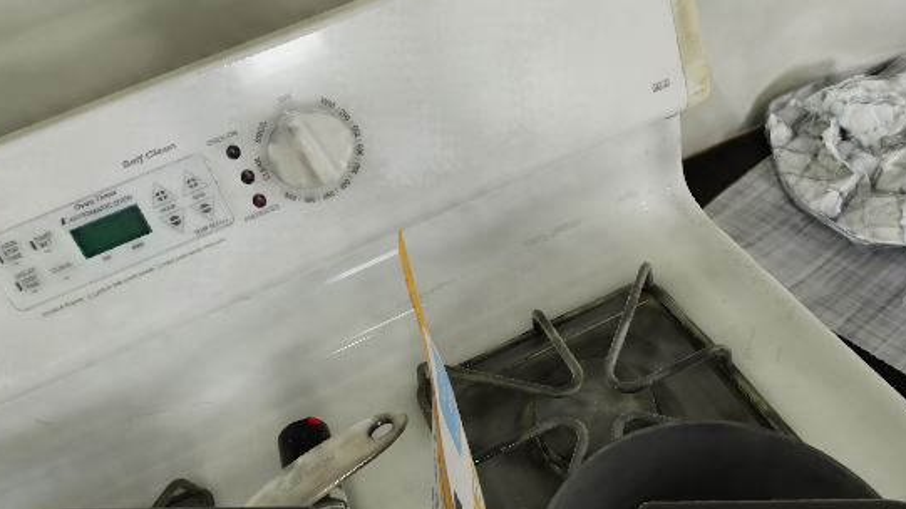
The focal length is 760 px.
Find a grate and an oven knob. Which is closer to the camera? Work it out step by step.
Grate: pixel (543, 322), depth ~ 57.5 cm
Oven knob: pixel (314, 143), depth ~ 46.9 cm
Depths: 46.9 < 57.5
Closer: oven knob
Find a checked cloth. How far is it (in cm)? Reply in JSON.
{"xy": [849, 149], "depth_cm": 88.0}
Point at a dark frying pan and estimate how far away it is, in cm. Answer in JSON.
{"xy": [327, 473], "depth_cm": 42.4}
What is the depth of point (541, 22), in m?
0.513
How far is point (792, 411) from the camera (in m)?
0.524
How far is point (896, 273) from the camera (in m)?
0.782
